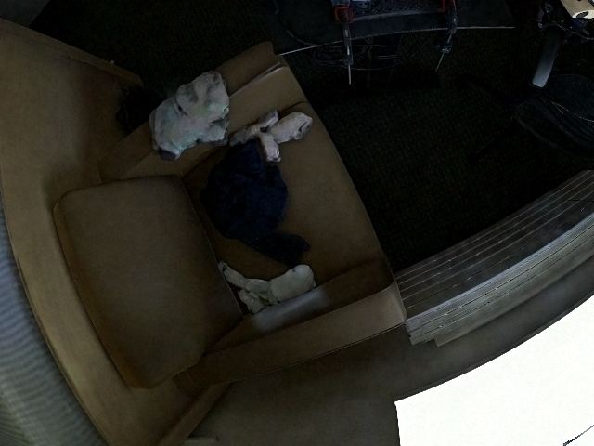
**Question:** how wide would u say the navy cloth at <232, 197> is
Answer in cm. Roughly is fine. Number only.
**Answer:** 27

**Question:** Say the depth of the shirt at <185, 113>. Answer in cm. Roughly is fine. Number only.
**Answer:** 68

